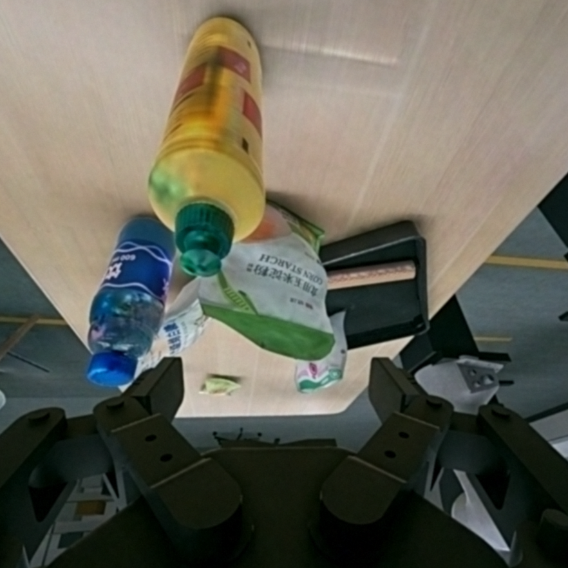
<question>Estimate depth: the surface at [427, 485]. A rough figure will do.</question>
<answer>around 8 centimetres</answer>
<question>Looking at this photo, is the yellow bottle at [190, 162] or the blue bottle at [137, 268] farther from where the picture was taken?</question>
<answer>the blue bottle</answer>
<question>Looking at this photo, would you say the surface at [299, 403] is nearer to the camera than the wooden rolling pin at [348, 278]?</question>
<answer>no</answer>
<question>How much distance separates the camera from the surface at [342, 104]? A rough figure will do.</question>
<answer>around 33 centimetres</answer>
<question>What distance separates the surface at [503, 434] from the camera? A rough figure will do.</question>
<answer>around 8 centimetres</answer>
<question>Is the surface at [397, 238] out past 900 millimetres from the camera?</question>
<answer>no</answer>
